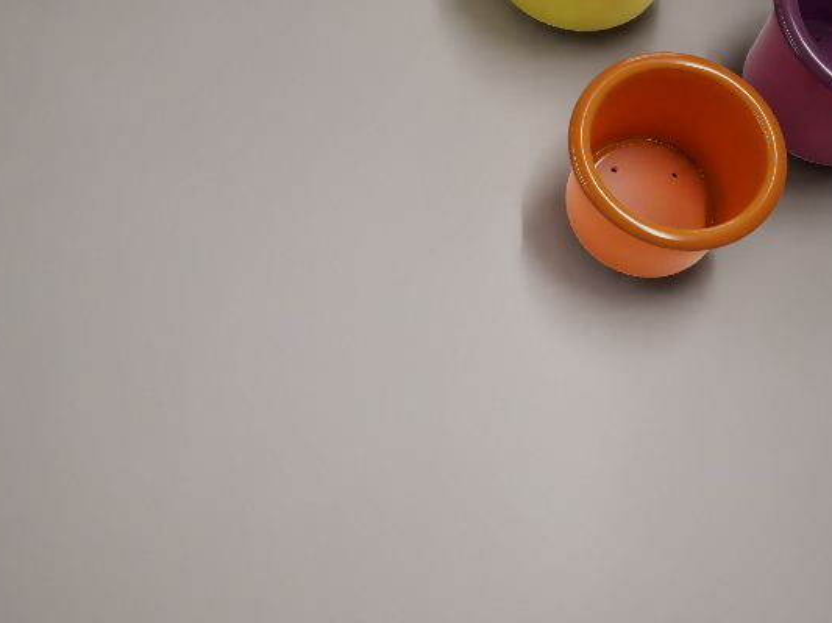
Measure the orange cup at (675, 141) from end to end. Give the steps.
Physical size ≈ 5.3 cm
Endpoints: (675, 53), (675, 272)
Apparent size = 272 - 53 = 219 px
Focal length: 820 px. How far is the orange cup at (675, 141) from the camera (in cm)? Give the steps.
Distance from the camera = focal length · physical size / apparent size = 820 · 5.3 / 219 = 19.8 cm
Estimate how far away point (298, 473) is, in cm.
19.1
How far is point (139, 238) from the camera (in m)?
0.206
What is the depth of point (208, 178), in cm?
21.2
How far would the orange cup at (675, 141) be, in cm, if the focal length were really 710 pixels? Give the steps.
Distance from the camera = focal length · physical size / apparent size = 710 · 5.3 / 219 = 17.2 cm
